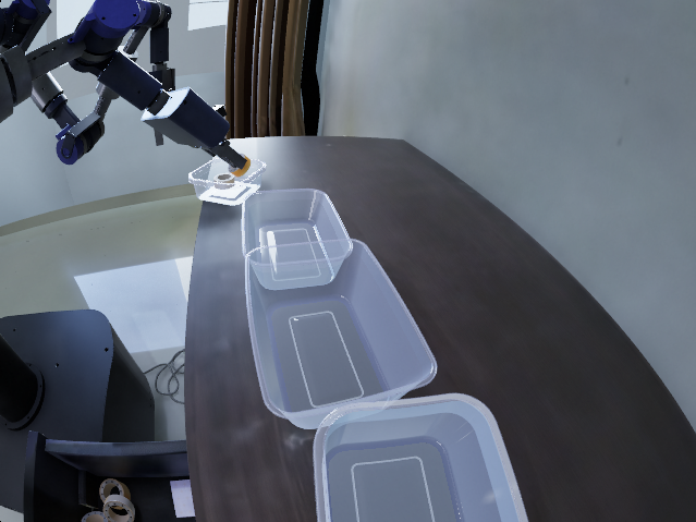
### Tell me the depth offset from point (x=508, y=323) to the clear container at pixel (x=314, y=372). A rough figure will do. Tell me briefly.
-8 centimetres.

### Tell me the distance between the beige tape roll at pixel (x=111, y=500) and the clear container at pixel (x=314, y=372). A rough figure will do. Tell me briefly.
It comes to 31 centimetres.

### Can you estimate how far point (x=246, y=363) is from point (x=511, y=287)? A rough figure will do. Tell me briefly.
My estimate is 36 centimetres.

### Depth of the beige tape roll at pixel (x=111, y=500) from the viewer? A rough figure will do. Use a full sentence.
The beige tape roll at pixel (x=111, y=500) sits about 19 centimetres away.

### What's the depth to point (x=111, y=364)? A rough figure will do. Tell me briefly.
51 centimetres.

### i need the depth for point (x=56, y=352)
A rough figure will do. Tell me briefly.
48 centimetres, roughly.

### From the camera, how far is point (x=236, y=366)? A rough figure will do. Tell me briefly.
It's about 25 centimetres away.

